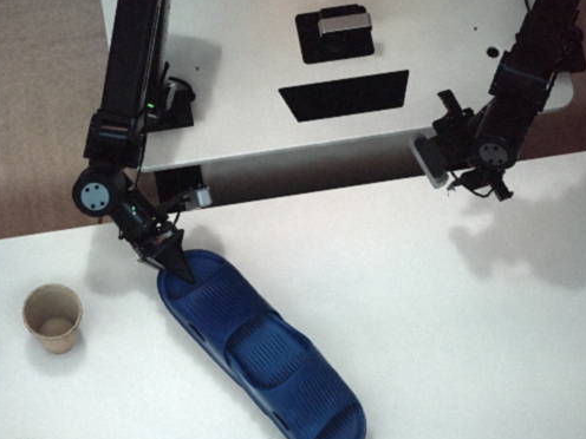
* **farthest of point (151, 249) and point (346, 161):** Point (346, 161).
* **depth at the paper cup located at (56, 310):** 279 centimeters.
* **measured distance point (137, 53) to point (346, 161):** 87 centimeters.
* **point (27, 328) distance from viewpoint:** 271 centimeters.
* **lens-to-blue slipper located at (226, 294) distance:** 269 centimeters.
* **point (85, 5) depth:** 389 centimeters.
